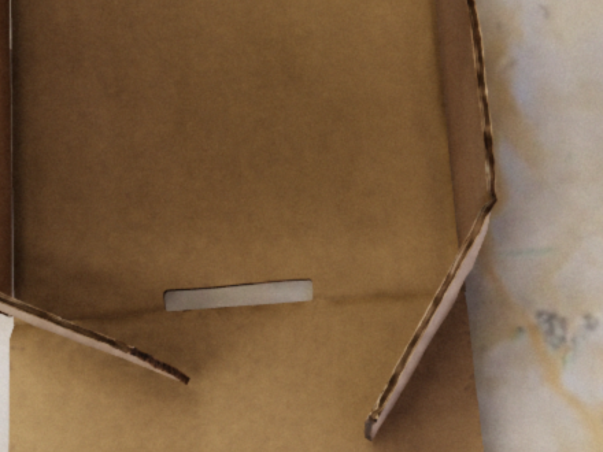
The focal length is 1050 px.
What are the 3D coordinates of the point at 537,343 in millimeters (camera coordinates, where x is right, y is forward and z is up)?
(47, 205, -23)

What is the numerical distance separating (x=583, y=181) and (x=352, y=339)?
57 millimetres

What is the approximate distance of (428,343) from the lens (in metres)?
0.200

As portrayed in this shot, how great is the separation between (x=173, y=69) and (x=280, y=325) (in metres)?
0.059

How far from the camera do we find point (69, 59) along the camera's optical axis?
0.223 meters

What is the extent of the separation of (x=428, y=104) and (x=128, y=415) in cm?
8.7

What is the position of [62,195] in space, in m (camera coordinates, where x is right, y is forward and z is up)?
(-0.049, 0.215, 0.006)

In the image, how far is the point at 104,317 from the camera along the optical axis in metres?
0.208

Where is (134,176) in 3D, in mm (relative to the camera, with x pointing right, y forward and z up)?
(-34, 215, 10)

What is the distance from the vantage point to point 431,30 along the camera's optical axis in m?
0.221

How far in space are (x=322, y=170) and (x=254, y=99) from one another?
0.021 m

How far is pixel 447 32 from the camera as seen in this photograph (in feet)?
0.655

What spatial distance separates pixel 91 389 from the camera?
0.203 meters

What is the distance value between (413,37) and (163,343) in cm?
8.2

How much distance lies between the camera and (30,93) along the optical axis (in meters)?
0.221

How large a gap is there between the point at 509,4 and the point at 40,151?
10.3cm

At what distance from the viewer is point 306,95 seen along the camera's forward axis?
8.59 inches

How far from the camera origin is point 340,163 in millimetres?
214
